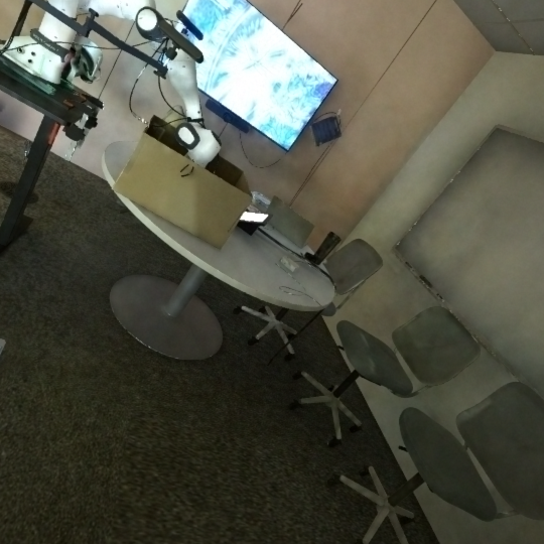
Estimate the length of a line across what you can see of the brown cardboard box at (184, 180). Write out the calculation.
Actual size ≈ 45.9 cm
Opposite edges: (133, 152), (243, 213)
Apparent size = √((243 - 133)² + (213 - 152)²) = 126 px
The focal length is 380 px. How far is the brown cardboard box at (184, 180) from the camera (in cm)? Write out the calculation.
Distance from the camera = focal length · actual size / apparent size = 380 · 45.9 / 126 = 138.4 cm
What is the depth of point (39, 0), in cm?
102.3
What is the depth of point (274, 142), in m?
3.26
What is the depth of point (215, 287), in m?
2.92
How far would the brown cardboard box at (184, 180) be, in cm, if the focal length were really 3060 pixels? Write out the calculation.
Distance from the camera = focal length · actual size / apparent size = 3060 · 45.9 / 126 = 1114.7 cm
